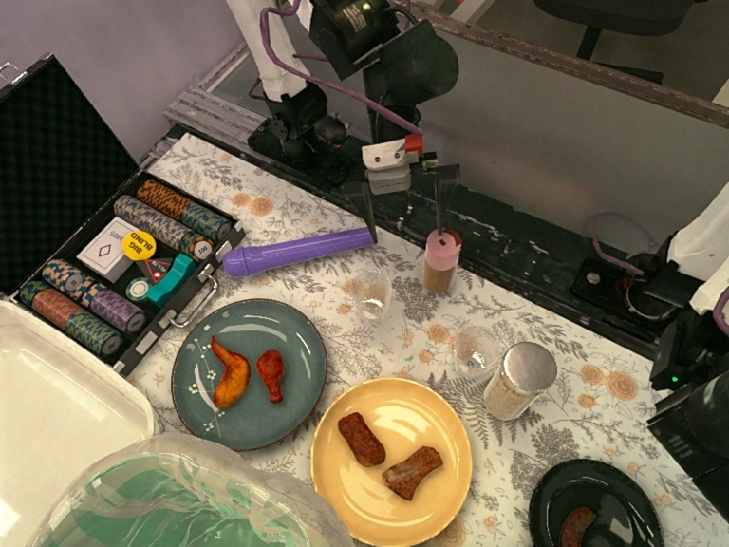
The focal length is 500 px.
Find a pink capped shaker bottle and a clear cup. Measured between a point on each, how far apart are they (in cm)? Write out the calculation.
Pink capped shaker bottle: pixel (444, 283), depth ~ 72.5 cm
Clear cup: pixel (368, 304), depth ~ 74.6 cm
Offset in the image plane ~ 11.5 cm
Depth offset = 74.6 - 72.5 = 2.1 cm
Straight-line distance = sqrt(offset in the image plane**2 + depth offset**2) = sqrt(11.5**2 + 2.1**2) = 11.7 cm
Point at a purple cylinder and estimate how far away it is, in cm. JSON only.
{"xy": [289, 252], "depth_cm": 76.4}
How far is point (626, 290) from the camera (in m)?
0.736
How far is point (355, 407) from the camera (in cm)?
67.2
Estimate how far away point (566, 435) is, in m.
0.651
